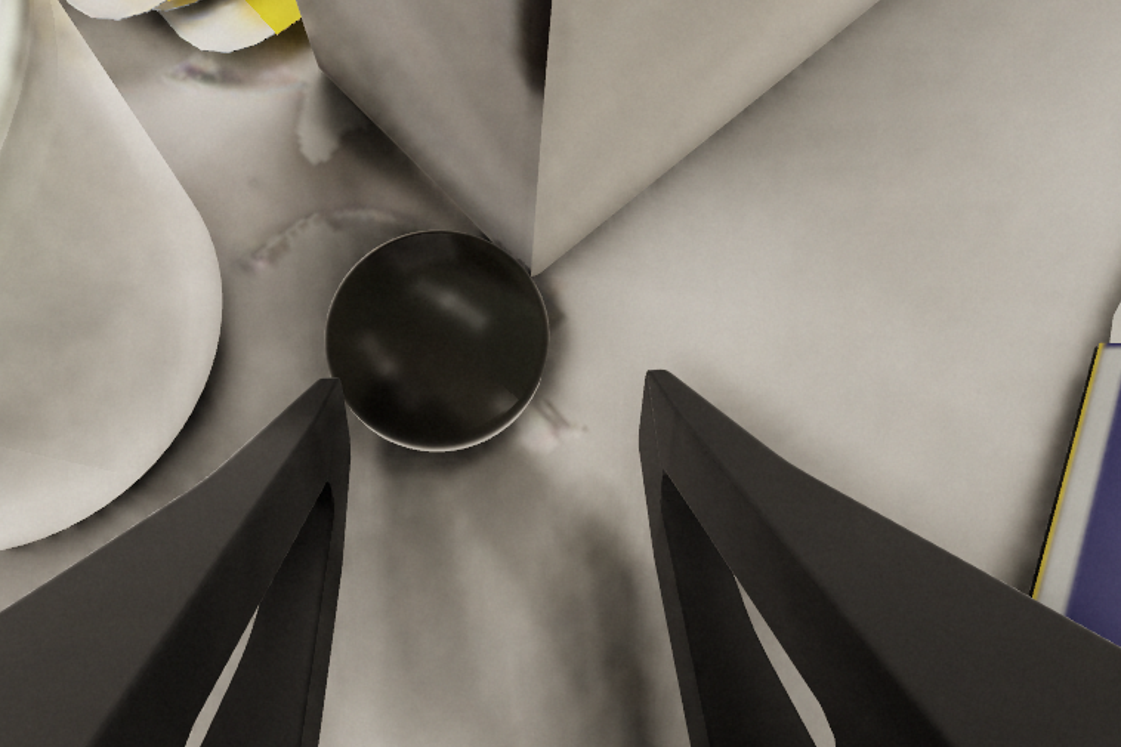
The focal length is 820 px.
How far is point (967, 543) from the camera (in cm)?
13.0
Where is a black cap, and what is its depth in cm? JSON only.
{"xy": [457, 326], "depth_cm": 13.0}
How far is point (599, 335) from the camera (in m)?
0.140
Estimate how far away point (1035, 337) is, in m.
0.141
